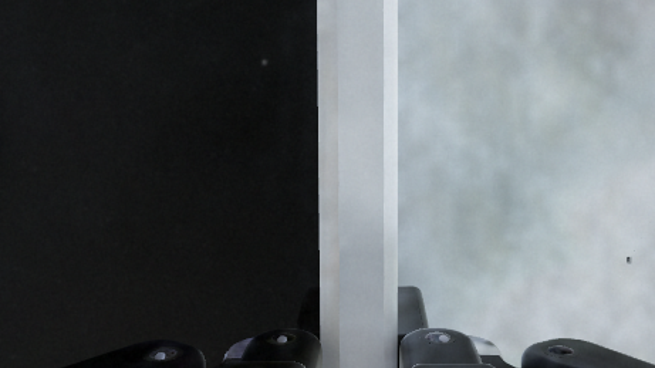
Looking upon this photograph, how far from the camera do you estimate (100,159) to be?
240 mm

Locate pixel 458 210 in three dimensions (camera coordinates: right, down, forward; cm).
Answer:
(4.0, 0.8, 23.8)

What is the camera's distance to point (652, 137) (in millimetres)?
236

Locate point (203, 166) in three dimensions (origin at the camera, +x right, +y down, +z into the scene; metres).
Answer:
(-0.038, -0.005, 0.241)

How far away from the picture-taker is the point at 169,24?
23.6 cm

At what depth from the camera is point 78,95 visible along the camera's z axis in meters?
0.238

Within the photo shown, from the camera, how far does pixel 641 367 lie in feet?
0.363

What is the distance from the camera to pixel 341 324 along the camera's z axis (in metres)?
0.125

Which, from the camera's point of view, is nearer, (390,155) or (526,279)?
(390,155)

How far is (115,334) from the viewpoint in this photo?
24.7 centimetres

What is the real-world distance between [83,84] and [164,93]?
2.4 centimetres

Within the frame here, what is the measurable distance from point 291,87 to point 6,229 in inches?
3.79

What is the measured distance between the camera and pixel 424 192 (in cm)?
23.7

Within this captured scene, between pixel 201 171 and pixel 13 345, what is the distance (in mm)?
78

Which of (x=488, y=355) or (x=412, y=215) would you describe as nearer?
(x=488, y=355)

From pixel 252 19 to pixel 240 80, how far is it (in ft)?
0.061

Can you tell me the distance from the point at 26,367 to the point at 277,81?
11.7 cm

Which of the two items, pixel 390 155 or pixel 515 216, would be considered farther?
pixel 515 216

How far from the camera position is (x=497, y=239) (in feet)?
0.785

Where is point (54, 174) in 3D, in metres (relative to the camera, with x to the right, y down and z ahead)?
(-0.082, -0.003, 0.241)

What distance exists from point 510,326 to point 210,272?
9.5 cm
